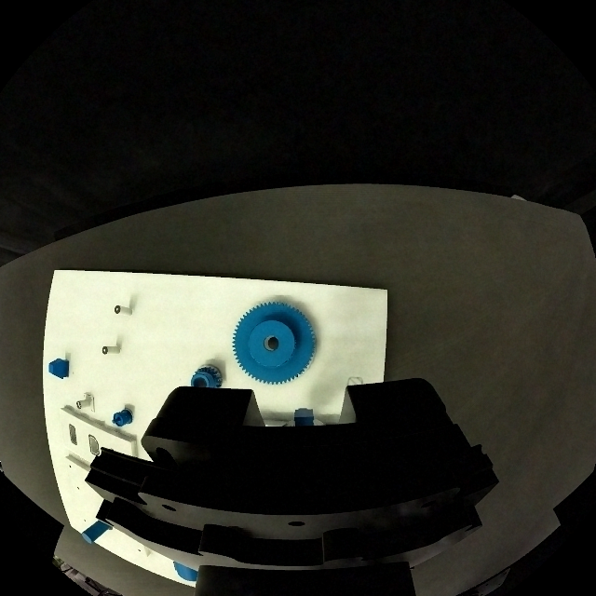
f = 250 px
The camera's distance to the spot at <518, 453> comes out to 16.9 centimetres.
The camera sees the spot at <318, 398> at a depth of 18.4 centimetres.
The camera sees the spot at <451, 413> at a depth of 18.4 centimetres.
